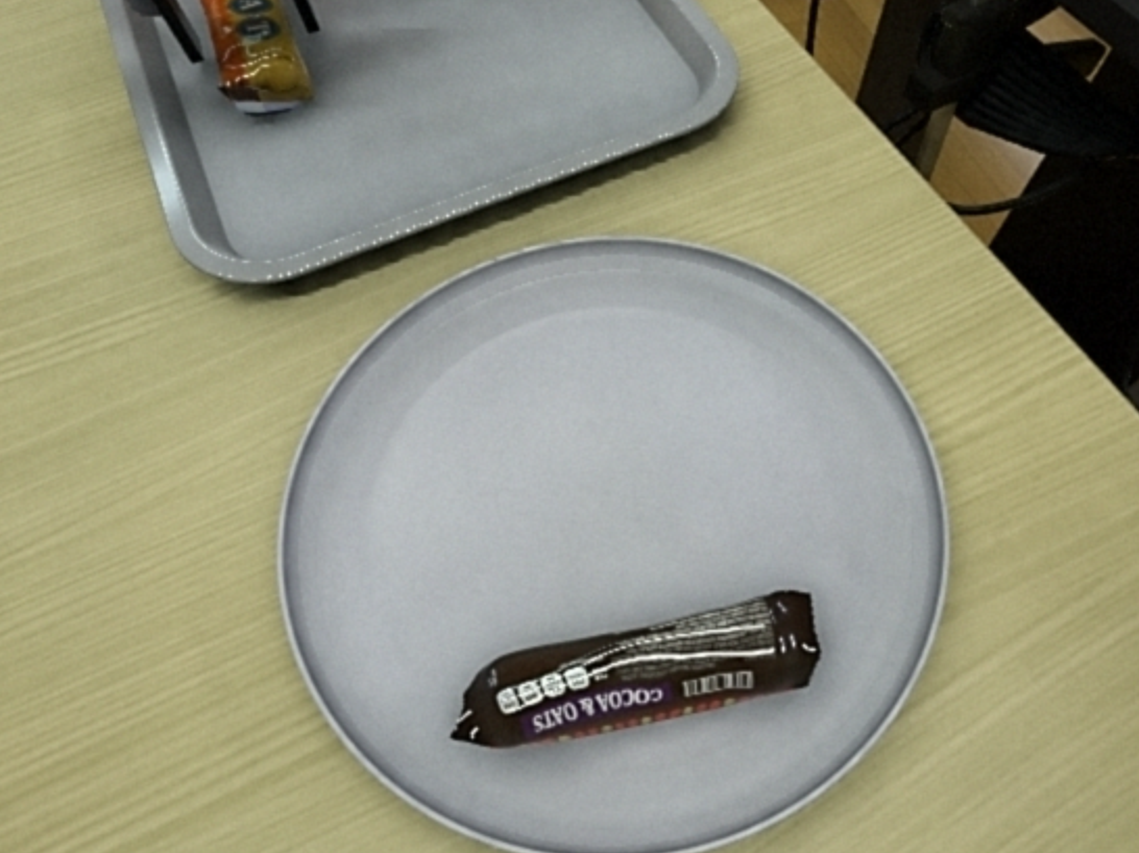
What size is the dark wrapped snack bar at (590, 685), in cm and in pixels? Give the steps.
Actual size ≈ 13.1 cm
Edges: (458, 715), (816, 634)
Size in the image = sqrt((816 - 458)^2 + (715 - 634)^2) = 367 px
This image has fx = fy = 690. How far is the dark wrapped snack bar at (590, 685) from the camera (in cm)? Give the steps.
Distance from the camera = focal length * actual size / size in the image = 690 * 13.1 / 367 = 24.6 cm
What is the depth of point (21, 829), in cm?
24.8
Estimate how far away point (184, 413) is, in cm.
31.2
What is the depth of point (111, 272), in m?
0.344
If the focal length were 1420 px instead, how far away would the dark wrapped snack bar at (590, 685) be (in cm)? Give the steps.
Distance from the camera = focal length * actual size / size in the image = 1420 * 13.1 / 367 = 50.7 cm
